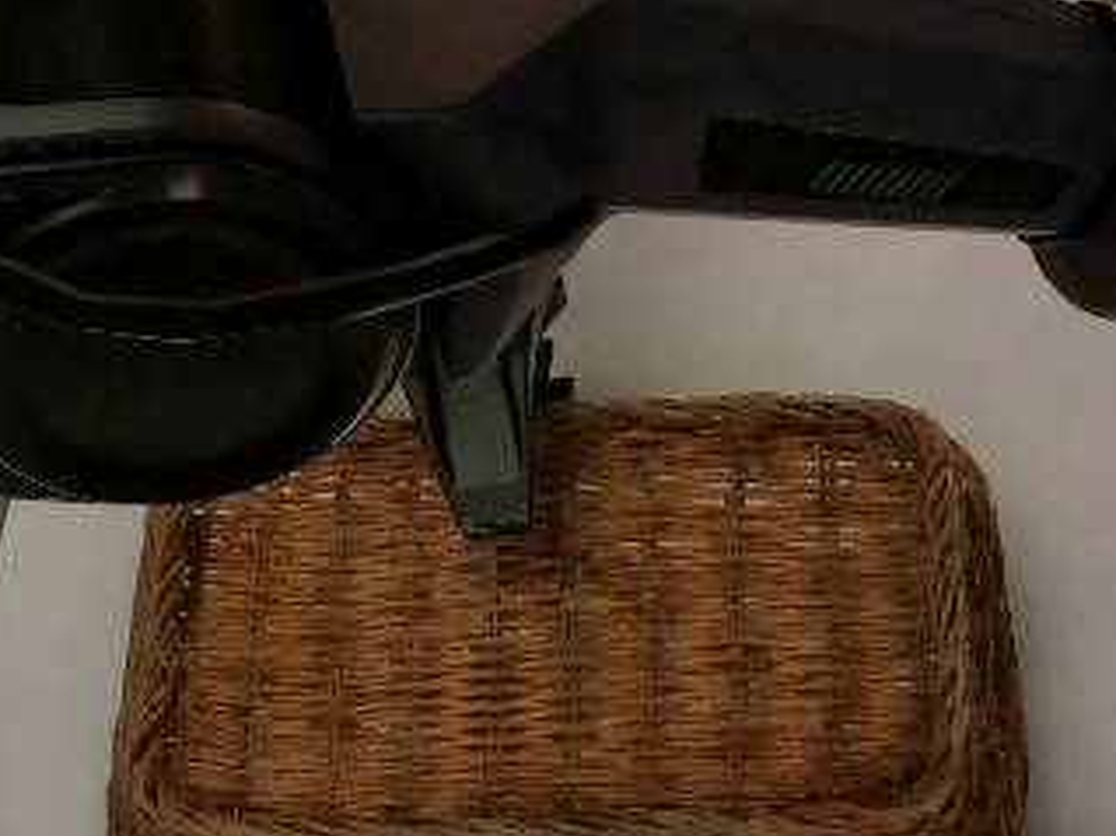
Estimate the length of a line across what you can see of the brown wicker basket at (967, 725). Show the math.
True size ≈ 28.1 cm
Edge pixels: (122, 683), (1020, 683)
Apparent size = 1020 − 122 = 898 px
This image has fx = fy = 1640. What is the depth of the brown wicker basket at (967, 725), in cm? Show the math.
Depth = focal length × true size ÷ apparent size = 1640 × 28.1 ÷ 898 = 51.3 cm
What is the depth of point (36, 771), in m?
0.585
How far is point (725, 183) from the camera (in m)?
0.224
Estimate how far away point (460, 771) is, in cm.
49.1
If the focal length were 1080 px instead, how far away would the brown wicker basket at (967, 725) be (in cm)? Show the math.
Depth = focal length × true size ÷ apparent size = 1080 × 28.1 ÷ 898 = 33.8 cm
